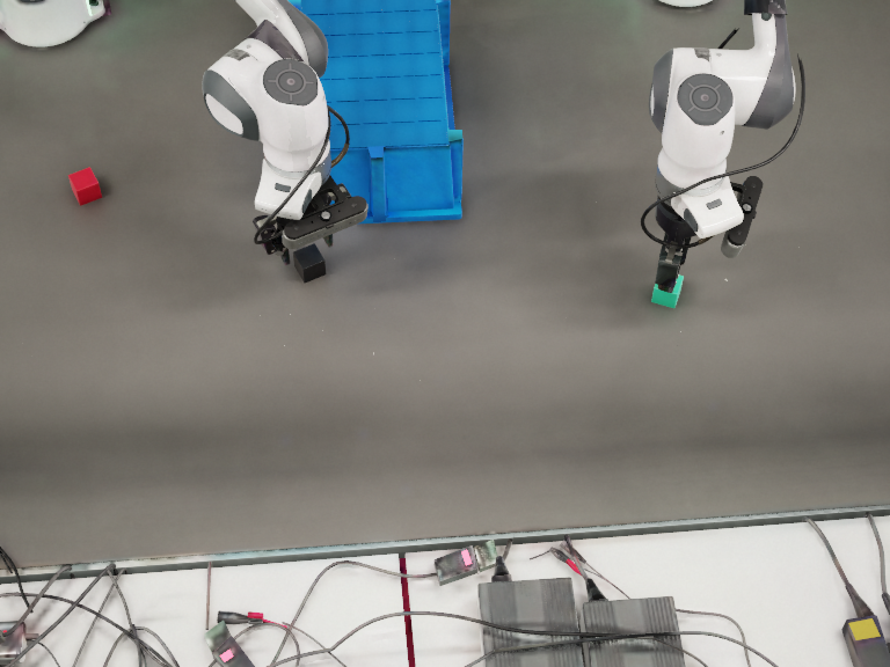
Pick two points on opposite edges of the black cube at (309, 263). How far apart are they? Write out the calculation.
True size ≈ 4.9 cm
Edge pixels: (303, 247), (316, 279)
Size in pixels = √((316 − 303)² + (279 − 247)²) = 35 px
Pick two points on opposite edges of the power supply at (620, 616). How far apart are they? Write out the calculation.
True size ≈ 12.1 cm
Edge pixels: (579, 619), (676, 613)
Size in pixels = √((676 − 579)² + (619 − 613)²) = 97 px
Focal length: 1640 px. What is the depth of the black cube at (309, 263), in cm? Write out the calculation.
Depth = focal length × true size ÷ size in pixels = 1640 × 4.9 ÷ 35 = 229.6 cm
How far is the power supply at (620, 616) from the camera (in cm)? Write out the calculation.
Depth = focal length × true size ÷ size in pixels = 1640 × 12.1 ÷ 97 = 204.6 cm
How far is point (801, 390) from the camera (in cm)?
228.4
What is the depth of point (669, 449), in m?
2.23
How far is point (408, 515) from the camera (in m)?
2.17
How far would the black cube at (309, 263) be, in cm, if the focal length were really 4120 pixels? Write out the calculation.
Depth = focal length × true size ÷ size in pixels = 4120 × 4.9 ÷ 35 = 576.8 cm
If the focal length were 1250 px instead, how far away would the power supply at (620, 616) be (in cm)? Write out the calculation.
Depth = focal length × true size ÷ size in pixels = 1250 × 12.1 ÷ 97 = 155.9 cm
